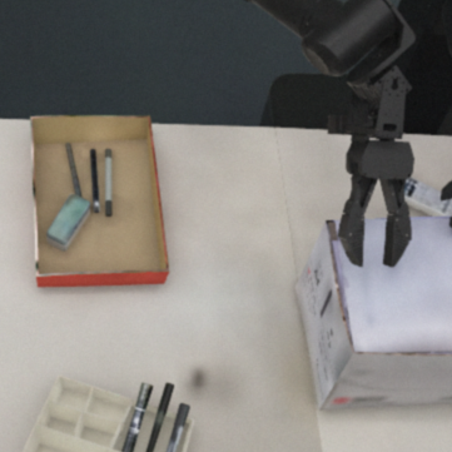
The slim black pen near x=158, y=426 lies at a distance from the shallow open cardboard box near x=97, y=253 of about 35 cm.
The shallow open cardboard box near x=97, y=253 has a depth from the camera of 161 cm.
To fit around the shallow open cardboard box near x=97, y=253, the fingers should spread 23 cm.
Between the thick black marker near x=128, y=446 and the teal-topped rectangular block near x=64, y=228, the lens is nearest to the thick black marker.
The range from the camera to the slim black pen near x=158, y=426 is 138 cm.
